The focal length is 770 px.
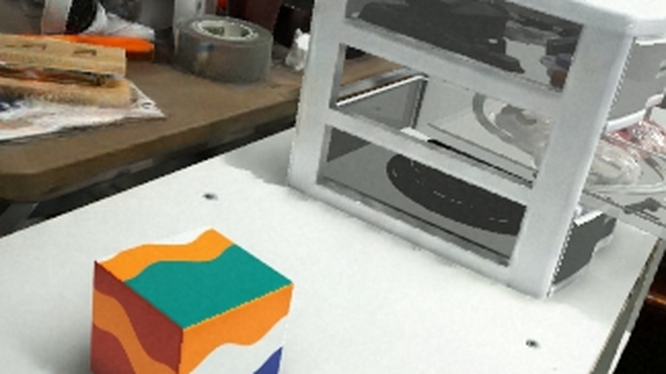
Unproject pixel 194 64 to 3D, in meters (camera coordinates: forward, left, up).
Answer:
(0.937, 0.159, 0.142)

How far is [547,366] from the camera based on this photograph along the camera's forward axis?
1.300 ft

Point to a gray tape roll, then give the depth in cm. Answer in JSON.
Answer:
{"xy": [204, 42], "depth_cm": 92.1}

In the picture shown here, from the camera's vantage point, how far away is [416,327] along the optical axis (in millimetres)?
410

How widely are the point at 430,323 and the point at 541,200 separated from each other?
96 millimetres

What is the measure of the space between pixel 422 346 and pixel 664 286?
3.790 feet

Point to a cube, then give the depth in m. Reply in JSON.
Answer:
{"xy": [192, 311], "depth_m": 0.297}

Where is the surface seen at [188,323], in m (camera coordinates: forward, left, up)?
(0.290, 0.052, -0.050)

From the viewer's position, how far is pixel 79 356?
1.153 feet

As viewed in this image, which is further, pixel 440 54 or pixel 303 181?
pixel 303 181

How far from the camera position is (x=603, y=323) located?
1.456ft

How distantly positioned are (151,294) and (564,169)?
0.237 m

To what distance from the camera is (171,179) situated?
51.9 centimetres

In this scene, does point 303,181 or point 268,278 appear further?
point 303,181

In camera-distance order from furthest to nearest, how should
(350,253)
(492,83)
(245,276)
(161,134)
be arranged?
(161,134) → (350,253) → (492,83) → (245,276)

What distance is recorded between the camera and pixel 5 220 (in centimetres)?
100.8

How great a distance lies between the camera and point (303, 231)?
1.594ft

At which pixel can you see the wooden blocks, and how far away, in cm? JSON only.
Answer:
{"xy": [46, 54], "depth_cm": 78.4}

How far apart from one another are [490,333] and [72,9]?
2.425ft

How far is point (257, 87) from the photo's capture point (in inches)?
37.18
